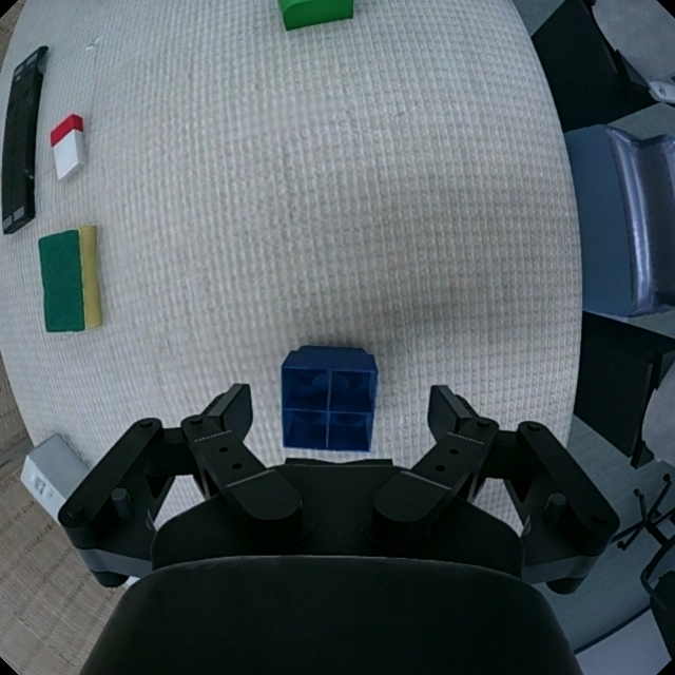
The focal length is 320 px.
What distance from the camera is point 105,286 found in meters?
0.252

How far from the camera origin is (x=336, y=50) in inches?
7.85

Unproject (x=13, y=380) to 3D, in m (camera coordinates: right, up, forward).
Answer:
(-0.459, -0.060, 0.283)

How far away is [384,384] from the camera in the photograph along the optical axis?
0.268 meters

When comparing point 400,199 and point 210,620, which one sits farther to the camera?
point 400,199

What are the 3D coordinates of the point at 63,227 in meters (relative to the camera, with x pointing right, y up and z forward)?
(-0.290, 0.117, 0.237)

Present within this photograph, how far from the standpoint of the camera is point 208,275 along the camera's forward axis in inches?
9.81

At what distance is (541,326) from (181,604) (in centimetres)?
30.4

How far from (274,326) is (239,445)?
18.3cm

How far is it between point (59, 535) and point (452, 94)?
96.8cm

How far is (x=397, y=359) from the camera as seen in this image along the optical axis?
0.858ft

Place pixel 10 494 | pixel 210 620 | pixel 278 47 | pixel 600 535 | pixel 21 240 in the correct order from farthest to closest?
1. pixel 10 494
2. pixel 21 240
3. pixel 278 47
4. pixel 600 535
5. pixel 210 620

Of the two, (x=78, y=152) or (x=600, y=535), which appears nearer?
(x=600, y=535)

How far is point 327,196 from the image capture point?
233 mm

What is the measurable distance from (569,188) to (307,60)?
10.18 inches

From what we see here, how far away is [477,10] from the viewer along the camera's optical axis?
17.3 cm

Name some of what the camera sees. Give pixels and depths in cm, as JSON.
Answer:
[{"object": "blue brick", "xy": [312, 412], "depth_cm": 26.2}, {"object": "long black flat bar", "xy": [21, 174], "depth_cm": 20.4}]

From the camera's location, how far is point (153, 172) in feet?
0.747
